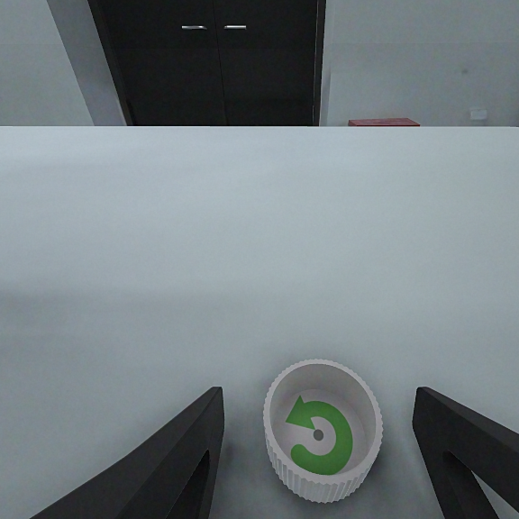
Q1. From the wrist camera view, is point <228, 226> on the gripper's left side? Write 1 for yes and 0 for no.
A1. 1

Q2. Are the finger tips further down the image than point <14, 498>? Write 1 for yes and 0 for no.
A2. 0.

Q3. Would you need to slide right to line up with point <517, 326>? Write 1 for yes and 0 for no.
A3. 1

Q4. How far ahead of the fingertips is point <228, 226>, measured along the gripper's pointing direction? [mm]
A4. 128 millimetres.

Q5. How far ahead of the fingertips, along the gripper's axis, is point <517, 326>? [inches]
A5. 1.7 inches.

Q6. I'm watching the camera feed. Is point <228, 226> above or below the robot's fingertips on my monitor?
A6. Above.

